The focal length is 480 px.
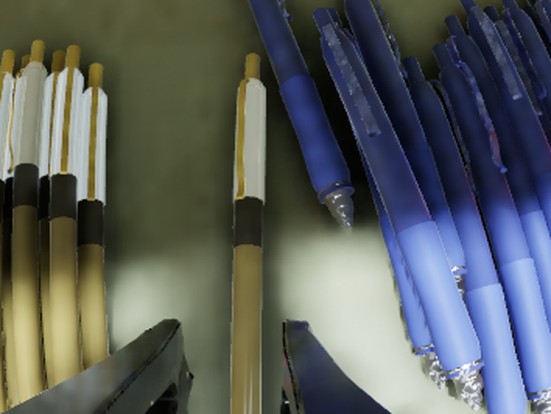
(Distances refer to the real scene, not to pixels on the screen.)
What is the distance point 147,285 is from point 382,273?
0.241ft

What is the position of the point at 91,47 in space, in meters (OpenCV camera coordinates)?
(-0.075, -0.066, 0.182)

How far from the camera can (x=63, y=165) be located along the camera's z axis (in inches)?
5.65

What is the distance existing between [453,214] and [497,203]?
0.016m

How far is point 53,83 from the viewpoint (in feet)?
0.526

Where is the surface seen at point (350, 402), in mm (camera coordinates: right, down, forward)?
(9, 24, 56)

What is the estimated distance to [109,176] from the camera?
0.160m

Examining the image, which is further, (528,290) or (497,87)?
(497,87)

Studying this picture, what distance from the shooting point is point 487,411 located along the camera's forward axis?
5.00 inches

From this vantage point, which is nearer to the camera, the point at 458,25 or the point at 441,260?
the point at 441,260

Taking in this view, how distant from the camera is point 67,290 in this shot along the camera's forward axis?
0.130m

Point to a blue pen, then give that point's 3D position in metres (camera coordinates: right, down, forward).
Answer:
(537,69), at (0.100, -0.054, 0.162)

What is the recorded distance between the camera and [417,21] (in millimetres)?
185

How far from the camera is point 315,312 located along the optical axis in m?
0.143

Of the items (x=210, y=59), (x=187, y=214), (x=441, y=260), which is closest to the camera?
(x=441, y=260)

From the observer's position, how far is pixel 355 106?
5.80 inches

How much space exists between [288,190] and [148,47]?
0.272ft

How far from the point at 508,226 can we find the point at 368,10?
9.5 centimetres
